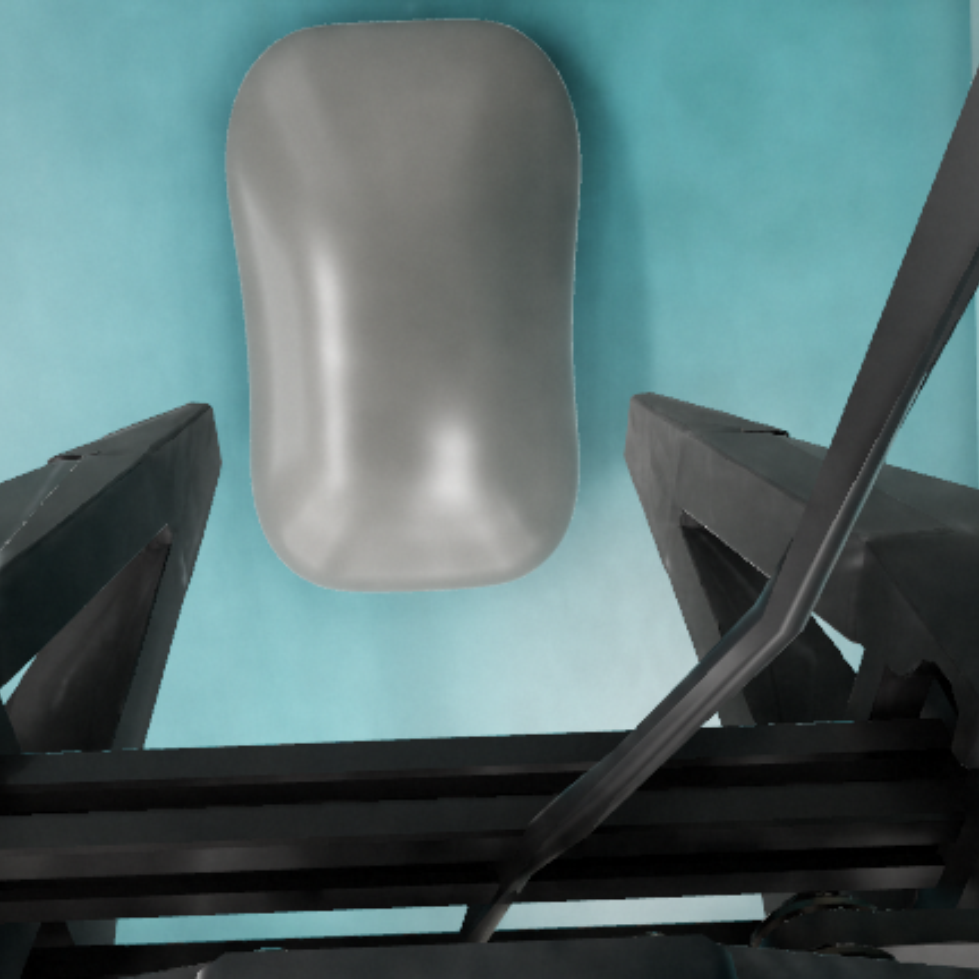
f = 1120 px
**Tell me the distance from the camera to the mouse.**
~189 millimetres.

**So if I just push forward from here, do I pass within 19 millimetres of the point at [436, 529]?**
No.

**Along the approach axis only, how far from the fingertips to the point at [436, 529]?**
~18 millimetres.

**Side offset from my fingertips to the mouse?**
Left by 7 millimetres.

